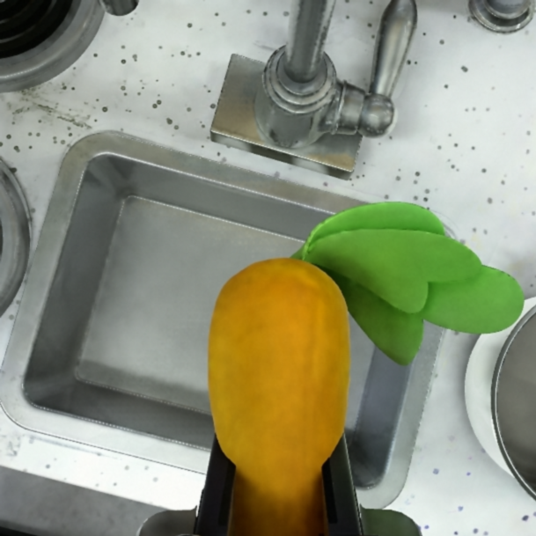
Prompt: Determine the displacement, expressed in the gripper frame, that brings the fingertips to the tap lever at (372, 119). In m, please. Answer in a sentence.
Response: Relative to the gripper's fingertips, the tap lever is positioned 0.050 metres right, 0.068 metres up and 0.202 metres forward.

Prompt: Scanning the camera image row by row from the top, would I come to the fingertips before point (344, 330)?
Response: No.

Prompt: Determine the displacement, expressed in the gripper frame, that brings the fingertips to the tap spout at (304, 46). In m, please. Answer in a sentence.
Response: Relative to the gripper's fingertips, the tap spout at (304, 46) is positioned 0.011 metres right, 0.104 metres up and 0.148 metres forward.

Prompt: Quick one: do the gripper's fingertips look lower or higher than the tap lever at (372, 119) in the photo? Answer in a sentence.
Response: In the photo, the gripper's fingertips appear lower than the tap lever at (372, 119).

